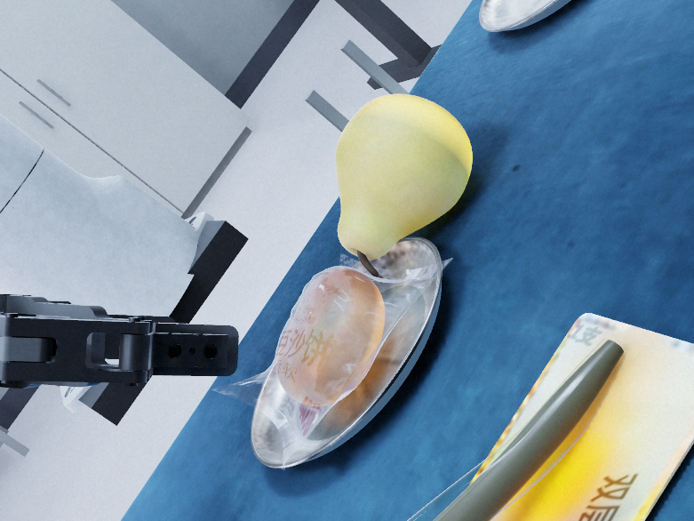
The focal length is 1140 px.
The z-distance from the camera to the yellow carded package at <624, 417> is 385 millimeters.
The z-distance from the camera to the point at <221, 405> is 689 millimeters.
The z-distance from the camera to the point at <101, 224> is 833 millimeters.
The z-distance from the camera to the point at <601, 230> is 479 millimeters.
